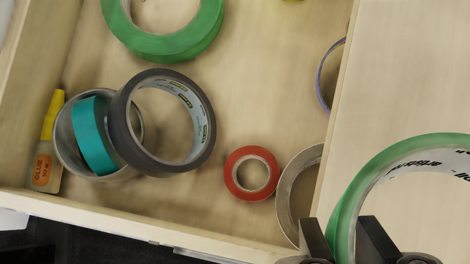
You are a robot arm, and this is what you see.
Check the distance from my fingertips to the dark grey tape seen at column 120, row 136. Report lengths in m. 0.243 m.
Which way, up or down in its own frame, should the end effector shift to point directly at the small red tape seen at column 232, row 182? Down.
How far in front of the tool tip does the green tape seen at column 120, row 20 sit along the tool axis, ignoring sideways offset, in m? 0.292 m.
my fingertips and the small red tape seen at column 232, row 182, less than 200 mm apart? No.
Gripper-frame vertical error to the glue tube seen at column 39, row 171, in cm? Down by 4.2 cm.
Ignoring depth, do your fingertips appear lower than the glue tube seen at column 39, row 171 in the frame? Yes.
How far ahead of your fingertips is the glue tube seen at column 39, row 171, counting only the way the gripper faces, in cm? 25.0 cm.
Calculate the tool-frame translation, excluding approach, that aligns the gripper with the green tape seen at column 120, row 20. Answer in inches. Left by 6.2 in / up by 3.7 in.
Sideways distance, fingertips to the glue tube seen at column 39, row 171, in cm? Left by 23.2 cm.
